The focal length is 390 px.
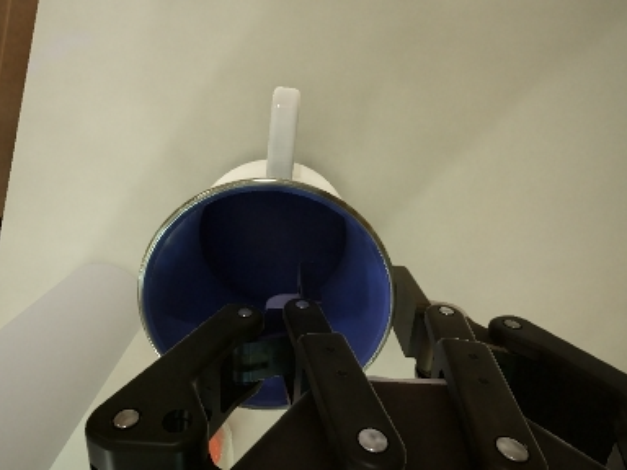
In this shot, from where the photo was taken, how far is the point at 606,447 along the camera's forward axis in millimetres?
107

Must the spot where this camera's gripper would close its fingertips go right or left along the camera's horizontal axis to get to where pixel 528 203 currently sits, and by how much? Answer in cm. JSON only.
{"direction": "right", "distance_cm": 10.6}

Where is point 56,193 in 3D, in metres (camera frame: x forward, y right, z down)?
(0.210, -0.147, -0.024)

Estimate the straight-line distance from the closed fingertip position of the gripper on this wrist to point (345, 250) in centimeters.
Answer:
5.4

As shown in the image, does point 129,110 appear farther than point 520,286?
No

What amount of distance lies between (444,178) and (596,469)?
0.542ft

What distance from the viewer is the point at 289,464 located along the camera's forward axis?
7.2 cm

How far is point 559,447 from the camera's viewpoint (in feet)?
0.27

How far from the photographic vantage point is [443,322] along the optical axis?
121 mm

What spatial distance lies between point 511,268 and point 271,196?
15.1 centimetres

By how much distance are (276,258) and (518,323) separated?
136 mm

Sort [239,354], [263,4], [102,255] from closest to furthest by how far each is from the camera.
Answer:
1. [239,354]
2. [263,4]
3. [102,255]

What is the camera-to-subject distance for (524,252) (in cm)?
24.2

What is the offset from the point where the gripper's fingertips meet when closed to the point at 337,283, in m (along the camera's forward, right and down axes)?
(0.046, -0.003, 0.006)

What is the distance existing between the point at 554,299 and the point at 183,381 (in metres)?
0.24

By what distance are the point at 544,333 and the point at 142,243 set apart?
0.20m

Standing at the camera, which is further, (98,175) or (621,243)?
(621,243)

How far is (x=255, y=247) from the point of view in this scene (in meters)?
0.23

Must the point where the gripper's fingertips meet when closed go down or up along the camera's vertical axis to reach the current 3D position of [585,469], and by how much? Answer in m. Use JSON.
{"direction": "down", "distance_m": 0.023}

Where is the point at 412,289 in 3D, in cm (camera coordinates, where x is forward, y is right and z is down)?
(14.6, 3.5, 2.0)

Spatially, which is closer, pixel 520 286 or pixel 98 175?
pixel 98 175

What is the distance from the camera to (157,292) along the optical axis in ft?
0.49

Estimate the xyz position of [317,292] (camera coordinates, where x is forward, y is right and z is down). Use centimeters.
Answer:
(13.8, 0.1, 2.0)

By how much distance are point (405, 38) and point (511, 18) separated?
0.05 metres

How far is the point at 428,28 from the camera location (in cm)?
19.9

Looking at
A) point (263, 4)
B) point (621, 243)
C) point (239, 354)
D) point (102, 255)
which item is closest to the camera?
point (239, 354)

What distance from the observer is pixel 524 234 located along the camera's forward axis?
0.783 ft
